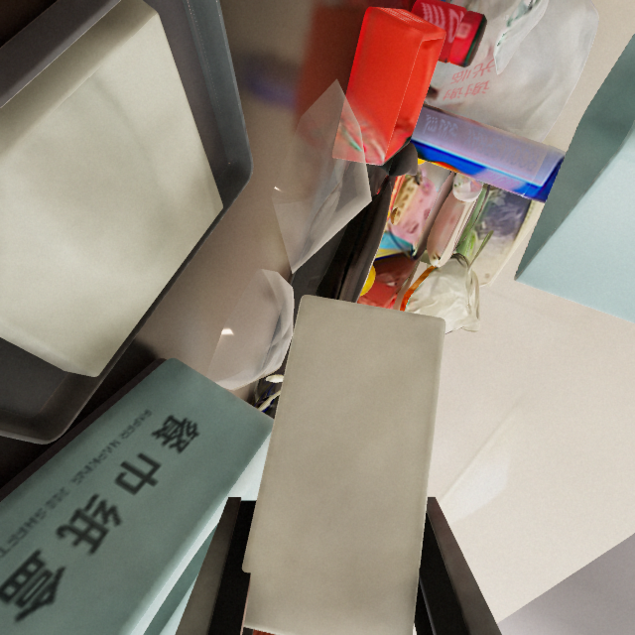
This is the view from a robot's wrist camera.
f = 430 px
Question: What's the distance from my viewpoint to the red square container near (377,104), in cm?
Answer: It's about 32.8 centimeters away.

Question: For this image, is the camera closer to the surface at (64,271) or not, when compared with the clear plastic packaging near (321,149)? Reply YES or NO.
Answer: YES.

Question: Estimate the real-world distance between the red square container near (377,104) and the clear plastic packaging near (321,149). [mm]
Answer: approx 74 millimeters

